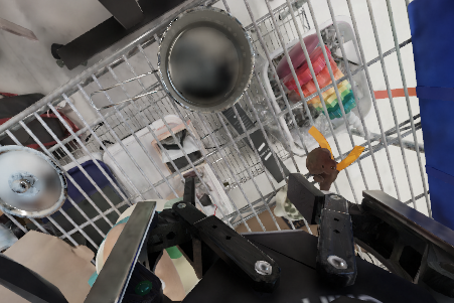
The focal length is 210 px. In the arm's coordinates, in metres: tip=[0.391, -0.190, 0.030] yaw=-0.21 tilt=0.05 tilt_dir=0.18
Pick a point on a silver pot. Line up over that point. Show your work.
Silver pot: at (222, 64)
Spot straight below the gripper: (220, 149)
Offset right in the image ≈ 0.003 m
Offset up in the image ≈ 0.099 m
Image right, in the arm's axes = (cos(yaw), sin(yaw)) = (cos(-0.21), sin(-0.21)) = (0.978, -0.208)
Image up, in the arm's axes = (-sin(yaw), cos(yaw)) = (0.208, 0.978)
Move = offset right × image right + offset up × image up = 0.003 × (0.978, -0.208) + 0.099 × (0.208, 0.978) = (0.024, 0.096) m
Target = tip + move = (0.391, -0.190) + (0.024, 0.096) = (0.415, -0.094) m
Distance to move = √(0.024² + 0.096²) = 0.099 m
Lined up to begin with (within 0.02 m)? 0.099 ≥ 0.02, so no
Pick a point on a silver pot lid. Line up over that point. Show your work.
Silver pot lid: at (21, 167)
Spot straight below the gripper: (220, 149)
Offset right in the image ≈ -0.240 m
Offset up in the image ≈ -0.006 m
Image right, in the arm's axes = (cos(yaw), sin(yaw)) = (cos(-0.21), sin(-0.21)) = (0.978, -0.208)
Image up, in the arm's axes = (-sin(yaw), cos(yaw)) = (0.208, 0.978)
Move = offset right × image right + offset up × image up = -0.240 × (0.978, -0.208) + (-0.006) × (0.208, 0.978) = (-0.236, 0.044) m
Target = tip + move = (0.391, -0.190) + (-0.236, 0.044) = (0.155, -0.146) m
Distance to move = √((-0.236)² + 0.044²) = 0.240 m
Lined up to begin with (within 0.02 m)? 0.240 ≥ 0.02, so no
